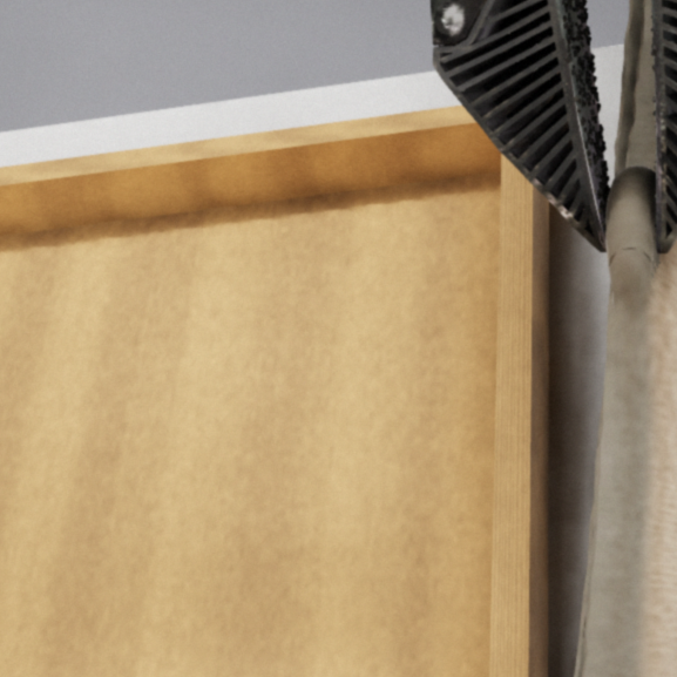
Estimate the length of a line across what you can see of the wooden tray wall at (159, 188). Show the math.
Actual size ≈ 1.9 cm
Edges: (154, 146), (163, 214)
Size in the image = √((163 − 154)² + (214 − 146)²) = 69 px
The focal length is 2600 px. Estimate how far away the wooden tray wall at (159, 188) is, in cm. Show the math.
Distance from the camera = focal length × actual size ÷ size in the image = 2600 × 1.9 ÷ 69 = 71.6 cm
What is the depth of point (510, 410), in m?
0.59
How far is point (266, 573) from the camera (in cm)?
59.1
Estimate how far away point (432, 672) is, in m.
0.56
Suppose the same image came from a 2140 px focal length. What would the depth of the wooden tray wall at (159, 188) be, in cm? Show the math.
Distance from the camera = focal length × actual size ÷ size in the image = 2140 × 1.9 ÷ 69 = 58.9 cm
